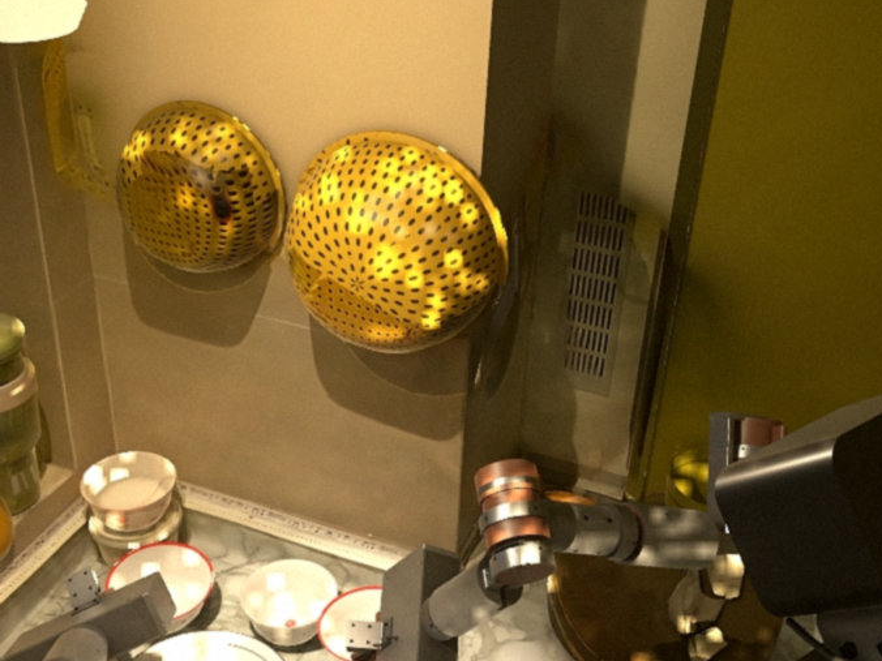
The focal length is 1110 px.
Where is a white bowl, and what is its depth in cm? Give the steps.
Location: (275, 609)
Opposite edges: (263, 636), (307, 560)
Apparent size = sqrt((307 - 263)**2 + (636 - 560)**2) = 88 px
Actual size ~ 10.6 cm
Distance from the camera = focal length * actual size / apparent size = 1110 * 10.6 / 88 = 133.7 cm
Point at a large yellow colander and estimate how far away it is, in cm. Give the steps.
Location: (384, 282)
Opposite edges: (359, 133), (427, 346)
Apparent size = sqrt((427 - 359)**2 + (346 - 133)**2) = 224 px
Actual size ~ 21.9 cm
Distance from the camera = focal length * actual size / apparent size = 1110 * 21.9 / 224 = 108.5 cm
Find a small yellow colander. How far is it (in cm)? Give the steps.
Location: (176, 158)
Opposite edges: (123, 151), (281, 230)
Apparent size = sqrt((281 - 123)**2 + (230 - 151)**2) = 177 px
Actual size ~ 17.5 cm
Distance from the camera = focal length * actual size / apparent size = 1110 * 17.5 / 177 = 109.7 cm
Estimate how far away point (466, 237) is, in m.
1.05
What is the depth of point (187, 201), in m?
1.10
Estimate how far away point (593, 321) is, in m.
1.40
